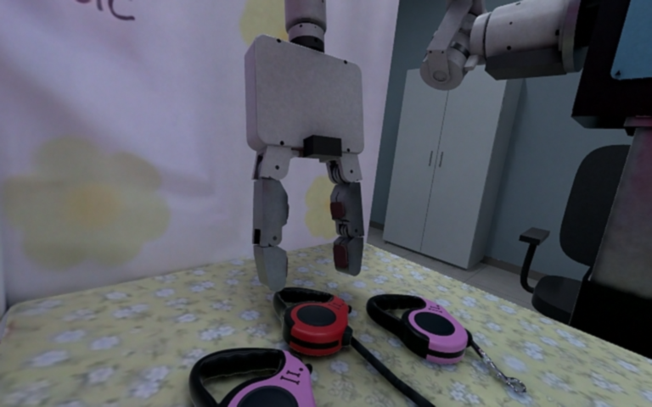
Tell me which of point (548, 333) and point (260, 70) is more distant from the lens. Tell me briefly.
Between point (548, 333) and point (260, 70), the one lying at greater depth is point (548, 333).
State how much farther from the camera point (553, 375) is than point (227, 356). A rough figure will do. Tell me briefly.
Point (553, 375) is farther from the camera than point (227, 356) by 5 cm.
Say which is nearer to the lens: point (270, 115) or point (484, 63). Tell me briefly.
The nearer to the camera, of point (270, 115) and point (484, 63), is point (270, 115).
